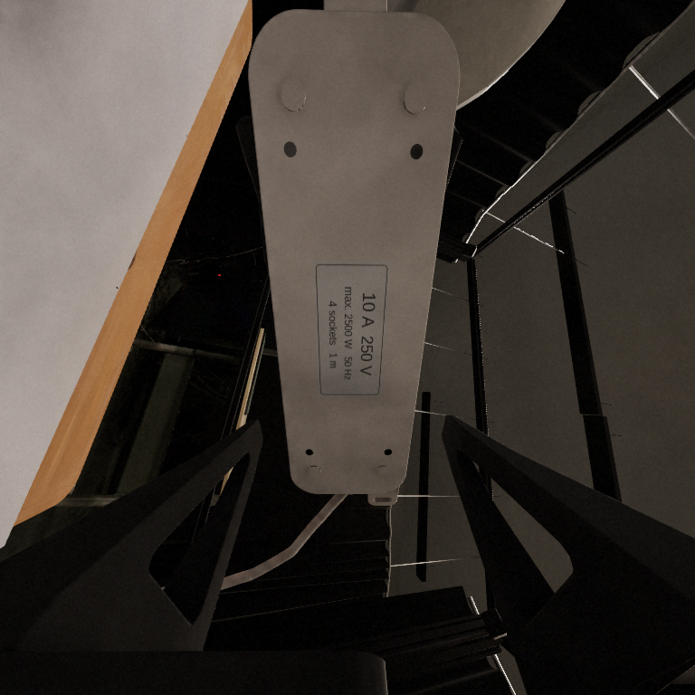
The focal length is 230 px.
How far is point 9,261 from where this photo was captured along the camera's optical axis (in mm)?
124

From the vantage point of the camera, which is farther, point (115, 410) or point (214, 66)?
point (115, 410)

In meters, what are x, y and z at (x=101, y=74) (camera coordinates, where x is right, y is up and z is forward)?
(-0.163, 0.181, 0.151)

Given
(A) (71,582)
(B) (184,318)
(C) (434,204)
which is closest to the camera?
(A) (71,582)

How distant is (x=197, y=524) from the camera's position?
826 millimetres

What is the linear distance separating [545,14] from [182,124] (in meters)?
0.334

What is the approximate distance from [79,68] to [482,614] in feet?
5.350

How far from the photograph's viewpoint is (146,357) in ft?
5.115

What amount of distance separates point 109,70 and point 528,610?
1.164 feet

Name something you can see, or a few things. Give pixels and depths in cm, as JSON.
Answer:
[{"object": "white power strip", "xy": [332, 271], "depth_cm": 9.4}]

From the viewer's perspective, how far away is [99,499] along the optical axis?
3.463 feet

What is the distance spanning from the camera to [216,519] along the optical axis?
85 millimetres

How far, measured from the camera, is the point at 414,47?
0.231 ft

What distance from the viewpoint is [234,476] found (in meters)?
0.095

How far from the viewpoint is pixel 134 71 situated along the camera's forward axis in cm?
17.6

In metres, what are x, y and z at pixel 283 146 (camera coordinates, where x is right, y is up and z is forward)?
(-0.022, 0.070, 0.079)

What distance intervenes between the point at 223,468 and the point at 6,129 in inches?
7.68

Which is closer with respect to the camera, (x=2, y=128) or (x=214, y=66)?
(x=2, y=128)
